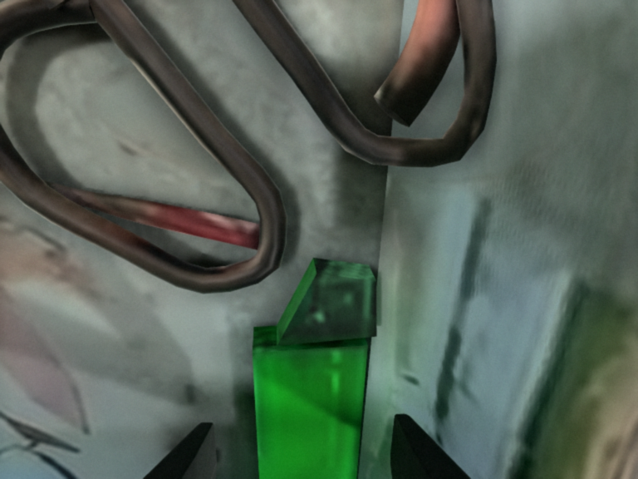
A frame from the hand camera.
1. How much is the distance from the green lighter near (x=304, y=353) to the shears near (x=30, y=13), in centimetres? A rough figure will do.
Roughly 8 centimetres in a straight line.
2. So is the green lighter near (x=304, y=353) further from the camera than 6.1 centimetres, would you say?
Yes.
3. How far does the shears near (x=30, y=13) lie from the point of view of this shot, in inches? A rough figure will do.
3 inches.
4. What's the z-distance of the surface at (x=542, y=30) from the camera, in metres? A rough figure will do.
The camera is 0.06 metres from the surface at (x=542, y=30).
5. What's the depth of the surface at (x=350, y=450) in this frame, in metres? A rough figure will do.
Its depth is about 0.11 metres.
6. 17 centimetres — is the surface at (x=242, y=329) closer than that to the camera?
Yes.
